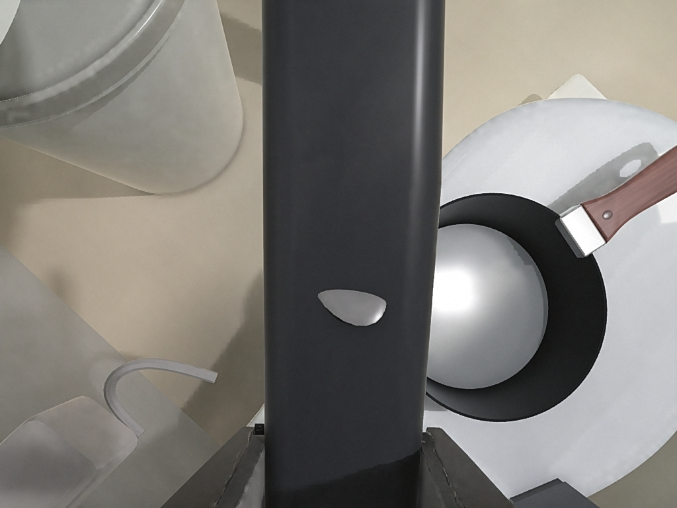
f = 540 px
From the viewpoint of this photo, pixel 35,482 is 37.2 cm away.
The distance between the lens and pixel 675,426 is 52.4 cm.
The depth of pixel 156,350 is 89.5 cm.
Of pixel 611,489 and pixel 594,232, the more distant from the viewpoint is pixel 611,489.
The 3D distance between pixel 594,232 and pixel 611,489 comes to 56.4 cm.
The distance from the camera to pixel 280,100 comes out to 7.4 cm.
Measured from the camera, pixel 561,378 is 46.1 cm away.
